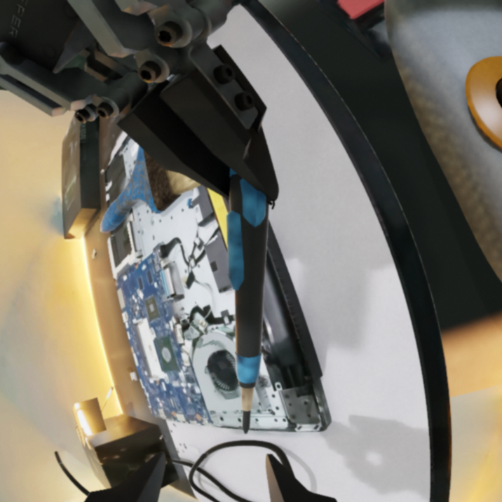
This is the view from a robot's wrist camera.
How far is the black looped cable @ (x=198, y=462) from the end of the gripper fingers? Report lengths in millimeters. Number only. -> 237
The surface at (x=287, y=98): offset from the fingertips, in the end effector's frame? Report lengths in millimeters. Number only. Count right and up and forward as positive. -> 51, 199, 87
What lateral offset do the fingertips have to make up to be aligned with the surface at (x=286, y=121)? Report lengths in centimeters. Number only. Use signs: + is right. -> 4.9
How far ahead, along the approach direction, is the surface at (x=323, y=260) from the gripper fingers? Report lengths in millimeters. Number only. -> 86
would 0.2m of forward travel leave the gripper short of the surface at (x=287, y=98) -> no
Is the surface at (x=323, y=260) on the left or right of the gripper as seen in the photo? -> right
